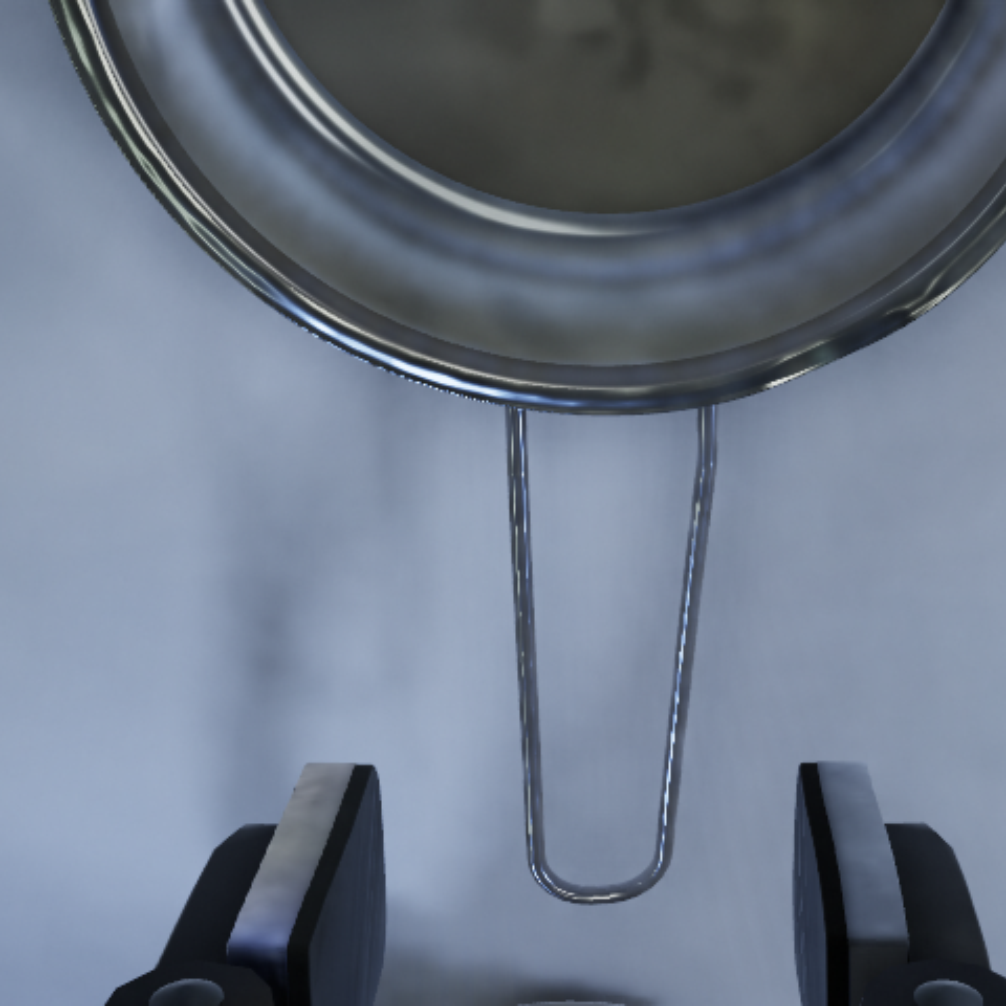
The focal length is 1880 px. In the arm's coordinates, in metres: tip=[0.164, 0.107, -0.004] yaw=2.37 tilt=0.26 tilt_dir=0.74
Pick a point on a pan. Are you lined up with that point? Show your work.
Pan: pixel (602, 137)
Spot straight below the gripper: (609, 538)
Error right in the image ≈ -0.001 m
Error up in the image ≈ 0.052 m
Image right, in the arm's axes = (cos(yaw), sin(yaw)) = (cos(2.37), sin(2.37)) = (-0.717, 0.697)
Image up, in the arm's axes = (-sin(yaw), cos(yaw)) = (-0.697, -0.717)
Move = error right × image right + error up × image up = -0.001 × (-0.717, 0.697) + 0.052 × (-0.697, -0.717) = (-0.036, -0.038) m
Target = tip + move = (0.164, 0.107) + (-0.036, -0.038) = (0.128, 0.069) m
Length of the move = √((-0.036)² + (-0.038)²) = 0.052 m
Lined up (within 0.02 m)? 0.052 ≥ 0.02, so no
